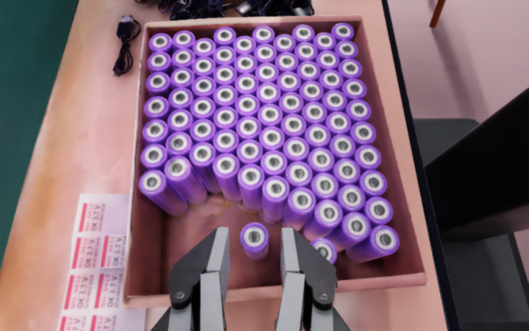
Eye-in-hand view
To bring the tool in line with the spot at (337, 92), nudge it right.
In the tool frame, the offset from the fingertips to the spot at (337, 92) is 59 mm right, 76 mm up and 86 mm forward.
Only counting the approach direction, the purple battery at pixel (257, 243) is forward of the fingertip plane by 14 mm.
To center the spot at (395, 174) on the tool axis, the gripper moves 95 mm right and 25 mm up.
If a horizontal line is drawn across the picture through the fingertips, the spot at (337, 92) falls above it.
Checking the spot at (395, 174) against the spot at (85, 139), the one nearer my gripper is the spot at (395, 174).
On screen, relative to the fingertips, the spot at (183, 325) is lower.
